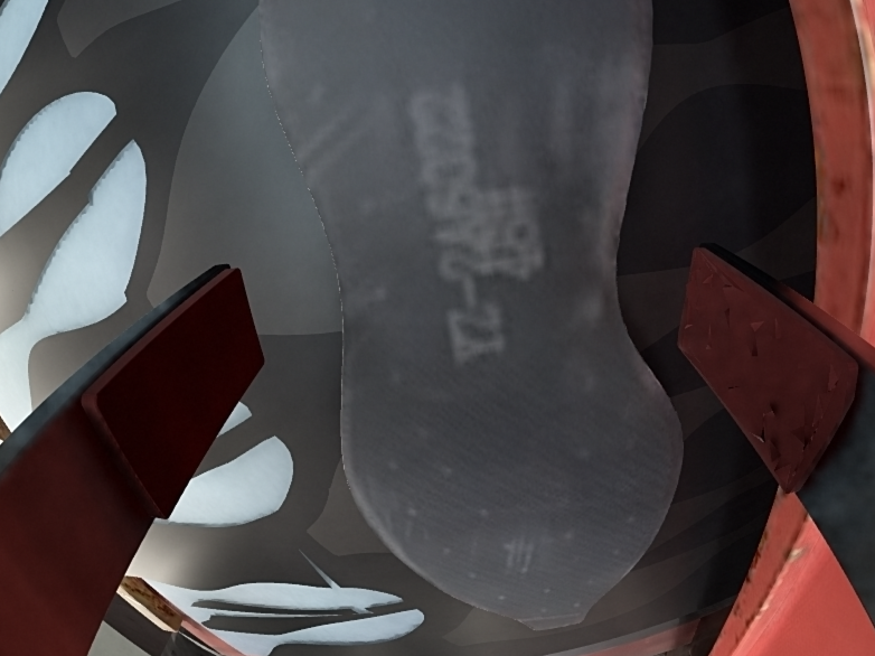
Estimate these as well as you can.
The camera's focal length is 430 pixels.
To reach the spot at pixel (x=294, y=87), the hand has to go left.
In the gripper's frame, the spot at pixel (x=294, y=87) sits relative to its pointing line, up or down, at 1.7 inches up.
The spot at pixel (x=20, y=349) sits 5.4 inches from the camera.
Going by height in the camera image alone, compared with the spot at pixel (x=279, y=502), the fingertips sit higher.
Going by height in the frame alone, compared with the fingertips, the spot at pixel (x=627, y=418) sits lower.
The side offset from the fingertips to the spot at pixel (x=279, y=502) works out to 3.5 inches left.
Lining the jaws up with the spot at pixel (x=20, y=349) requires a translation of 9.2 inches left and 1.6 inches down.
